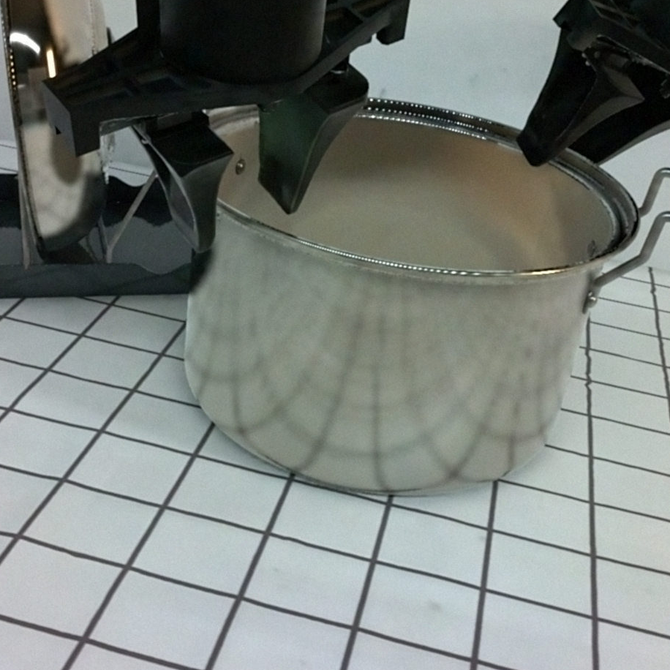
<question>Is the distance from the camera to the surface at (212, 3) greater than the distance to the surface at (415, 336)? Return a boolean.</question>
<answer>false</answer>
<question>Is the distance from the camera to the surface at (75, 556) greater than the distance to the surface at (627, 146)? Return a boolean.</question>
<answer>false</answer>
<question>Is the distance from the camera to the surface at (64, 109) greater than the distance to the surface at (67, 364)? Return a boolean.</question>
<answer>false</answer>
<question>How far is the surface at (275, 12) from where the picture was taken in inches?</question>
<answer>approximately 12.0 inches</answer>
